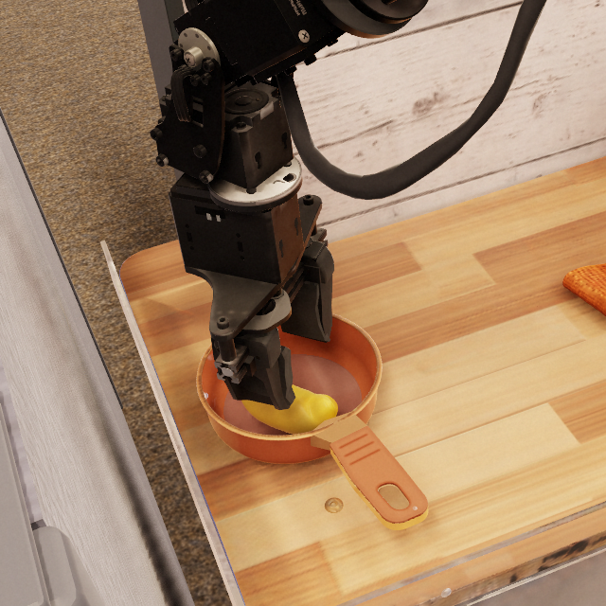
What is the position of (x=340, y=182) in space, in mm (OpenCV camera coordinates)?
(12, -37, 325)

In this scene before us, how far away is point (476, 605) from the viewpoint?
48.5cm

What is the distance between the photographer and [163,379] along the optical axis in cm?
55.1

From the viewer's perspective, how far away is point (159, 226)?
5.095 ft

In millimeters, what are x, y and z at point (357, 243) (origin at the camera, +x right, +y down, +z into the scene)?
(32, -35, 621)

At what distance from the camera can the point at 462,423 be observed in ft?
1.665

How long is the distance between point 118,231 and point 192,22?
120.9 cm

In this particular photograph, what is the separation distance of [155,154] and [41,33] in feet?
1.818

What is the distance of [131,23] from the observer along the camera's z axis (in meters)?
2.075

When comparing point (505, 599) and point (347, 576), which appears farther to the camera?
point (505, 599)

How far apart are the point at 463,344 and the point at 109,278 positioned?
99.1 cm

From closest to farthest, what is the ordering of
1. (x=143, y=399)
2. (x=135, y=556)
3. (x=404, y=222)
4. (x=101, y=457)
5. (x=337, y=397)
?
(x=135, y=556), (x=101, y=457), (x=337, y=397), (x=404, y=222), (x=143, y=399)

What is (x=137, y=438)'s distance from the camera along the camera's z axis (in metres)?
1.239

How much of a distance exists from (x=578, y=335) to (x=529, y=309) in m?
0.031

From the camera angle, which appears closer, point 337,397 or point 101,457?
point 101,457

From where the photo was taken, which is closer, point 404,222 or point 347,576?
point 347,576

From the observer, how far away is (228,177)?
16.28 inches

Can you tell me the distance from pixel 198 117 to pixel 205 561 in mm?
777

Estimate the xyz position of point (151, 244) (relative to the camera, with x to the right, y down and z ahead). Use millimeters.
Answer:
(-219, -84, 1522)

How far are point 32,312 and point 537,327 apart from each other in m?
0.290

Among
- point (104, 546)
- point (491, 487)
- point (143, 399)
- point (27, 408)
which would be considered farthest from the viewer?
point (143, 399)

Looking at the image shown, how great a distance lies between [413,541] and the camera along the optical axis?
0.460m

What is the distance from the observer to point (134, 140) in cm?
174.2
